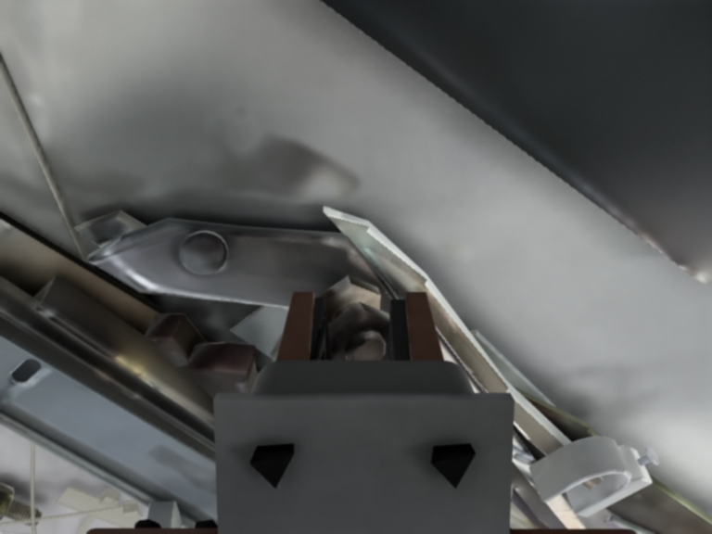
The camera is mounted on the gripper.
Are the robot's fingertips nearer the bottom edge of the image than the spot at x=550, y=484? No.
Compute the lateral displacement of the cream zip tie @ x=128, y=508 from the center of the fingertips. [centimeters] Approximately 7.0 cm to the left.
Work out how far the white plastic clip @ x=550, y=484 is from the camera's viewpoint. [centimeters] It's roughly 21.1 cm from the lens.
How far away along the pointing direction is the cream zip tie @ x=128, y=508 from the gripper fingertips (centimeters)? The cream zip tie @ x=128, y=508 is 2.8 cm ahead.
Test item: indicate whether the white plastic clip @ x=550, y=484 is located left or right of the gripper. I'm going with right.
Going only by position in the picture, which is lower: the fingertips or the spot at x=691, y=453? In the picture, the spot at x=691, y=453 appears lower than the fingertips.
